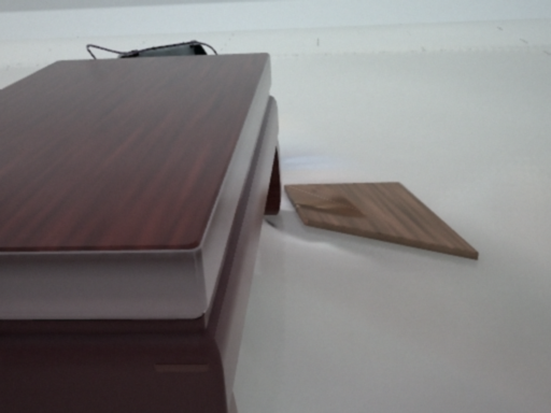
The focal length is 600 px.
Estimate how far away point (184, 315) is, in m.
0.70
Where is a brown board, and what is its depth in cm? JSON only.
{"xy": [417, 225], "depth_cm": 170.3}
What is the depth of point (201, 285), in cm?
68.1
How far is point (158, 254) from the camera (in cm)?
66.2
